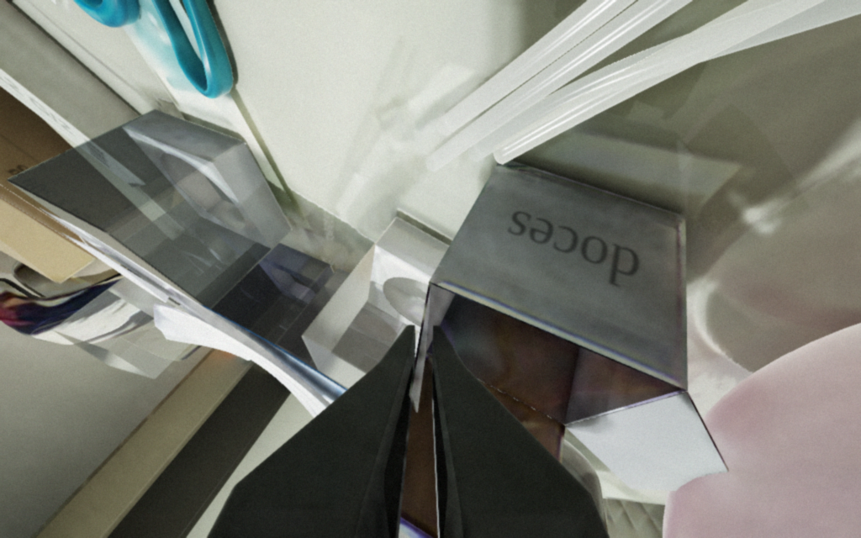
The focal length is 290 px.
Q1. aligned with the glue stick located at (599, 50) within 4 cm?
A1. No

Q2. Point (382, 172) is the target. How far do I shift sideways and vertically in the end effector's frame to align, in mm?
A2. Left by 26 mm, then up by 47 mm

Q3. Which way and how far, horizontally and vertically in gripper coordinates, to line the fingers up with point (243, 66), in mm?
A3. Left by 99 mm, then up by 100 mm

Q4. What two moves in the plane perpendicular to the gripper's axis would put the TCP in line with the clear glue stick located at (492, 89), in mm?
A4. Right by 24 mm, then up by 86 mm

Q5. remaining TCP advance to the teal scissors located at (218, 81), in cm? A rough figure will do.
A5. 9 cm

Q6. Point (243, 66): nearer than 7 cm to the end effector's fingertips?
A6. No

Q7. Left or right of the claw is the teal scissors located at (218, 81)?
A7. Left

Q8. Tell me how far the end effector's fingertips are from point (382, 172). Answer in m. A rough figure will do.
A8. 0.10 m

